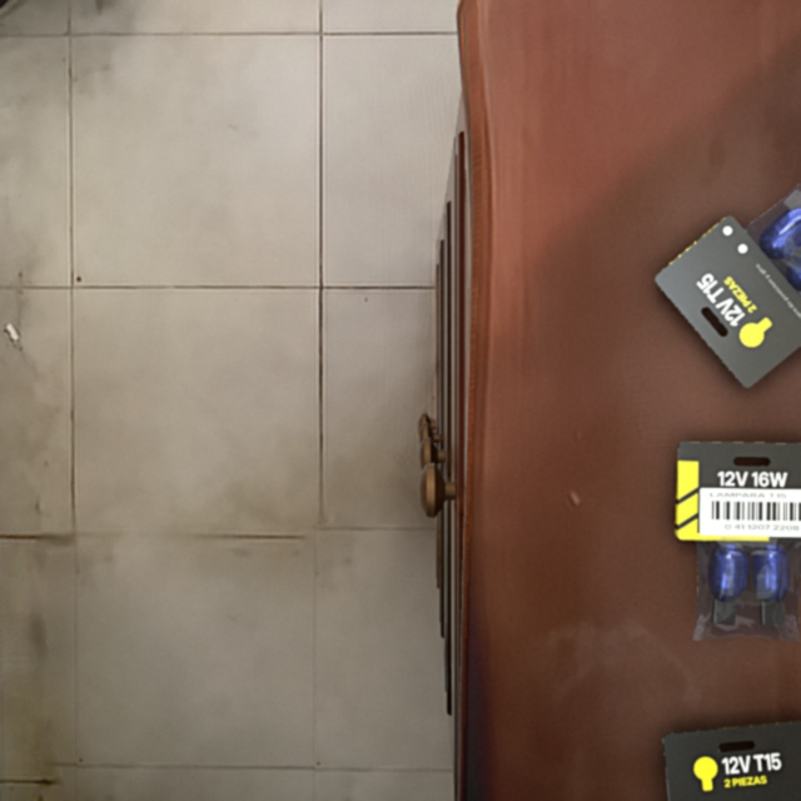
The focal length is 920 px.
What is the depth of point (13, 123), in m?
1.228
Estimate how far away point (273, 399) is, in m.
1.234
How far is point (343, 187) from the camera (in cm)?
122.3
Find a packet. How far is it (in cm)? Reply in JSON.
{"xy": [766, 511], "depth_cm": 36.6}
